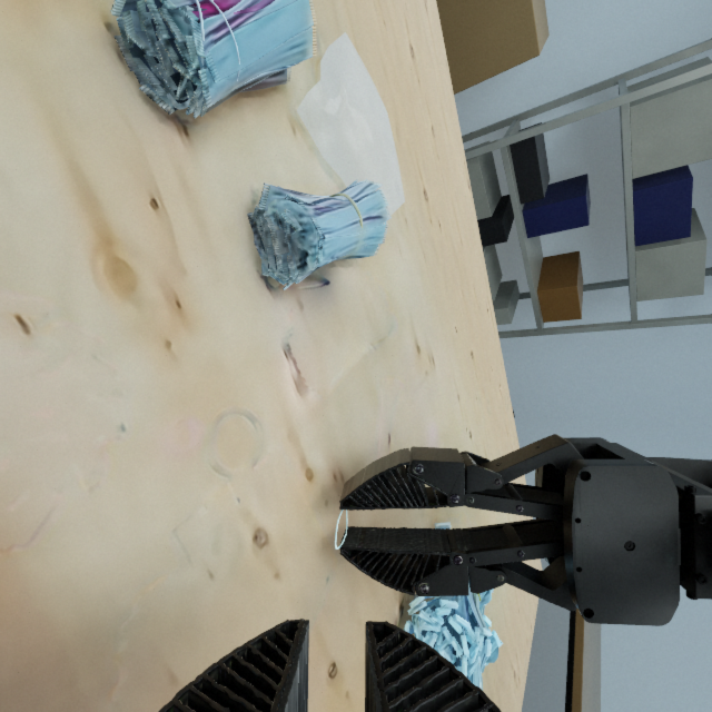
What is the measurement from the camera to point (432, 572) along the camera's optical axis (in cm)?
21.1

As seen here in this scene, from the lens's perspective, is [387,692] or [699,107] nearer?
[387,692]

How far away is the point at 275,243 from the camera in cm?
18.6

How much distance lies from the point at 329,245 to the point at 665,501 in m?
0.204

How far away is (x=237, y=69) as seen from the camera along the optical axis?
15.9 centimetres

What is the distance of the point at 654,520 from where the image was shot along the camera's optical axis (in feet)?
0.601

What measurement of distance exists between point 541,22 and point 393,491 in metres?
1.891

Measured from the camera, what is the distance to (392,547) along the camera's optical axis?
214 mm

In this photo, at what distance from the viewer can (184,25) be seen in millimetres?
141

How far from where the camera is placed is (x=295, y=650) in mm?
90

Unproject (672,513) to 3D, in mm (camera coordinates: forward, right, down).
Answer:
(182, 151, 75)

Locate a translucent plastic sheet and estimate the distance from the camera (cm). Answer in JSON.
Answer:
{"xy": [340, 115], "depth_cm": 23.8}

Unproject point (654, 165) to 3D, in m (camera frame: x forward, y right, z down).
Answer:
(1.484, 1.163, -0.743)

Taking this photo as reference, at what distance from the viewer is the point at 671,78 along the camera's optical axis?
1.264 metres

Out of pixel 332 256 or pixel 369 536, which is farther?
pixel 369 536

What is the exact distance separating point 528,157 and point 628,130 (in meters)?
0.350

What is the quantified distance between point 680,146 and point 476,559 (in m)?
1.885
